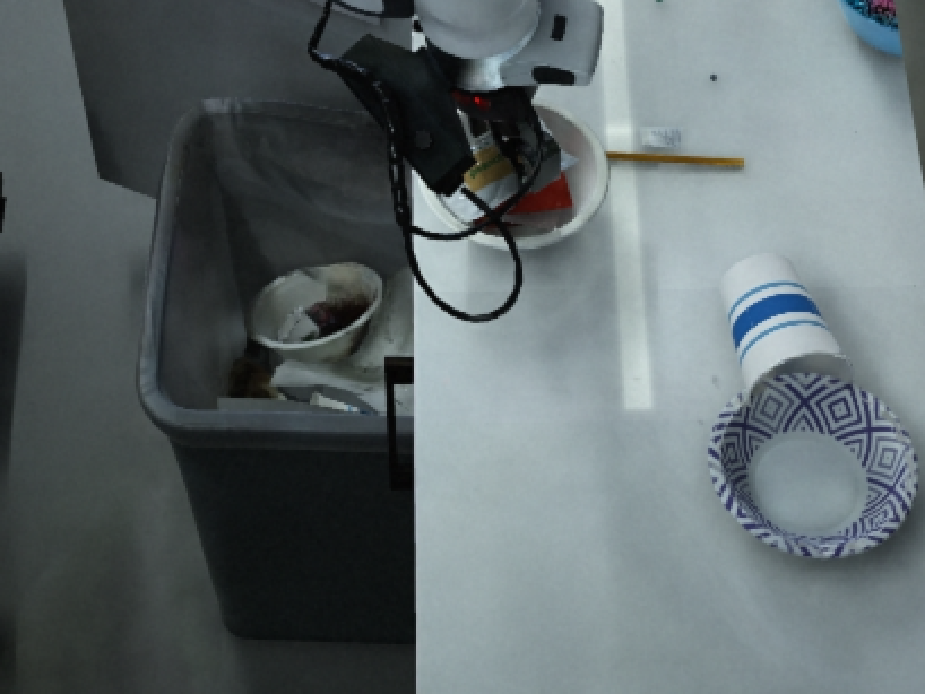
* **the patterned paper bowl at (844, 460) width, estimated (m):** 0.16
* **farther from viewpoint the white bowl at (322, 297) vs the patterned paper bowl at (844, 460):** white bowl
